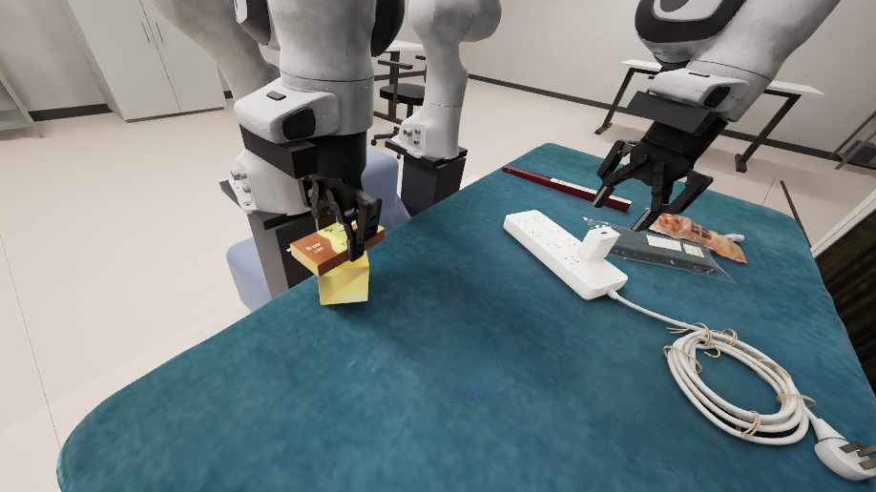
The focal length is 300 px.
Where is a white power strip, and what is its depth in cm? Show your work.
Location: (552, 236)
Edge pixels: (507, 215), (618, 296)
Apparent span = √((618 − 507)² + (296 − 215)²) = 137 px
True span ≈ 24.7 cm
Distance from the camera = focal length × true span / apparent span = 300 × 24.7 / 137 = 54.1 cm
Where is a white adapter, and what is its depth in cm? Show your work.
Location: (594, 241)
Edge pixels: (586, 261), (608, 226)
Apparent span = √((608 − 586)² + (261 − 226)²) = 41 px
True span ≈ 7.2 cm
Distance from the camera = focal length × true span / apparent span = 300 × 7.2 / 41 = 52.7 cm
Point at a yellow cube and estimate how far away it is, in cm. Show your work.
Location: (355, 278)
Edge pixels: (317, 280), (368, 275)
Apparent span = √((368 − 317)² + (280 − 275)²) = 51 px
True span ≈ 6.9 cm
Distance from the camera = focal length × true span / apparent span = 300 × 6.9 / 51 = 40.6 cm
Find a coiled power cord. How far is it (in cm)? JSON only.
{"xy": [836, 447], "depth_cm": 33.4}
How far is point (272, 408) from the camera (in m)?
0.334
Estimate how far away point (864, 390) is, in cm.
41.6
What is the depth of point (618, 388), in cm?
38.8
